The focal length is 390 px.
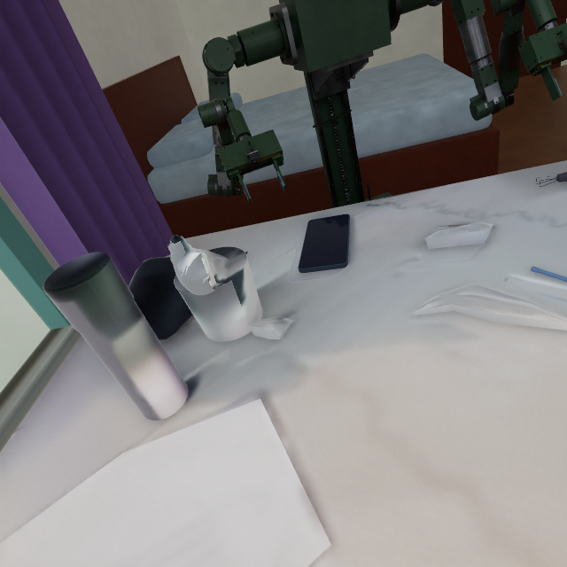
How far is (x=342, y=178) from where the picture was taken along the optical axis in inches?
65.79

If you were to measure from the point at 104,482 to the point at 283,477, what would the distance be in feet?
0.652

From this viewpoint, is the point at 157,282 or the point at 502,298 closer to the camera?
the point at 502,298

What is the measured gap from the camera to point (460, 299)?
487 mm

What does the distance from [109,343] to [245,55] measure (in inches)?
42.07

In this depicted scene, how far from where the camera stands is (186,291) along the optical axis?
0.504 meters

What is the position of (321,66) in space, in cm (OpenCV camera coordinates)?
(11.2, -64.7, 116.6)

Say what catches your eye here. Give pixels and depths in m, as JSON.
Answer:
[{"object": "whitish container", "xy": [202, 283], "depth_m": 0.435}, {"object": "thermos bottle", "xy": [104, 301], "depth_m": 0.375}, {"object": "dark phone", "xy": [329, 252], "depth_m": 0.652}, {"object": "small crumpled scrap", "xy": [273, 325], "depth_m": 0.533}]

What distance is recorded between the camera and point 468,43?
120.1 cm

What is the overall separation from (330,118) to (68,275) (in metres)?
1.376

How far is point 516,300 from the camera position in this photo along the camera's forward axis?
471mm

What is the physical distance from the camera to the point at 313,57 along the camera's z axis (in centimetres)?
114.8

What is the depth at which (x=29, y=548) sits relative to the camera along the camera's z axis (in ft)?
1.253

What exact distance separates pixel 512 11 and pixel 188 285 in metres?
1.150

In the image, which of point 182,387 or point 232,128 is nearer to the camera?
point 182,387

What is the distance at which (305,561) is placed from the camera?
312 millimetres

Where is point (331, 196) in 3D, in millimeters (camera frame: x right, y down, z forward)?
(206, -373, 1673)
